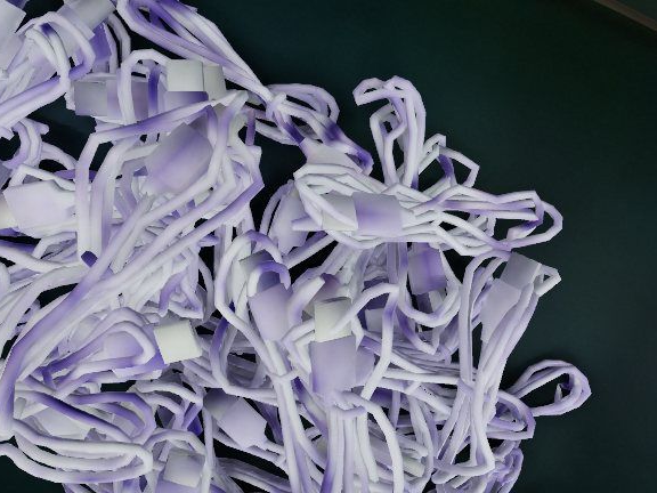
Along the camera's viewing axis, the spot at [576, 21] is 21.6 centimetres out.
The spot at [3, 176] lies at roughly 17.0 centimetres from the camera.
The z-distance from the camera to the spot at [283, 314] is 15.7 centimetres.
The range from the camera to the spot at [545, 199] is 22.6 centimetres.
In this photo, of the spot at [90, 77] and the spot at [543, 491], the one closer to the camera is the spot at [90, 77].
From the viewpoint of this photo, the spot at [434, 412] is 20.6 centimetres away.
Measured point to point, the spot at [283, 314] and the spot at [576, 21] are 17.6 centimetres apart.
The estimated distance from the spot at [3, 176] to the spot at [90, 77] is 4.7 centimetres.
